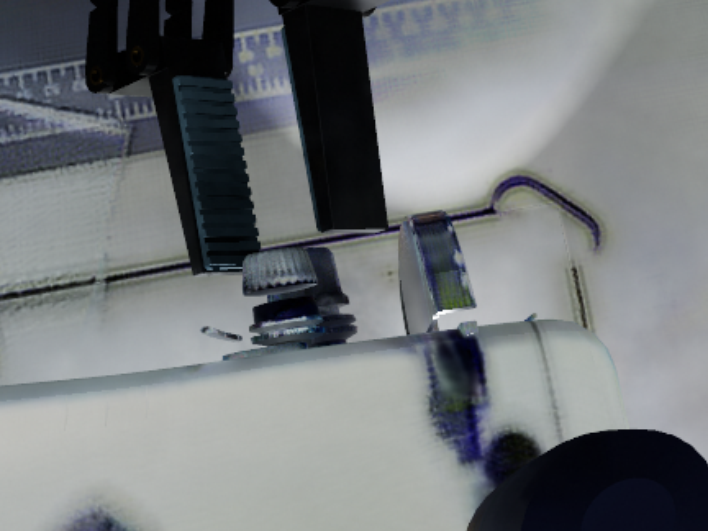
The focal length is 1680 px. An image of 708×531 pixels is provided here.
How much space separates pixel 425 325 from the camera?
1.322ft

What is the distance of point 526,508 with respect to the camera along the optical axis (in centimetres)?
24.7

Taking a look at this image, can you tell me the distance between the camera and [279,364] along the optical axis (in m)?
0.380

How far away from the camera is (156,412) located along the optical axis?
374 millimetres

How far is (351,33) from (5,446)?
17.0 cm

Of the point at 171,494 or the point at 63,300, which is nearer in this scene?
the point at 171,494

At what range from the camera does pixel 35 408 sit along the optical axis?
0.375 m

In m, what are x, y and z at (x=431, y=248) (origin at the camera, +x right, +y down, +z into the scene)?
(0.017, -0.004, 0.376)

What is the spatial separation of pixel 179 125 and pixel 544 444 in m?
0.180

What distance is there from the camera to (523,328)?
386 mm

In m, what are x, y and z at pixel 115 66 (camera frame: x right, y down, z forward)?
(-0.074, -0.062, 0.519)

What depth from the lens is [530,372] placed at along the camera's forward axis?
379 mm

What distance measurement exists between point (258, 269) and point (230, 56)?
152 mm

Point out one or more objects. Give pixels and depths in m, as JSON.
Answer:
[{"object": "ribbed knob", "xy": [264, 281], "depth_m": 0.392}]

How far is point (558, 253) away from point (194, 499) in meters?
0.275

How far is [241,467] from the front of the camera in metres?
0.372

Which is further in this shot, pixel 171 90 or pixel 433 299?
pixel 171 90

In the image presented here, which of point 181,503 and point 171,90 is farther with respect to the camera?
point 171,90
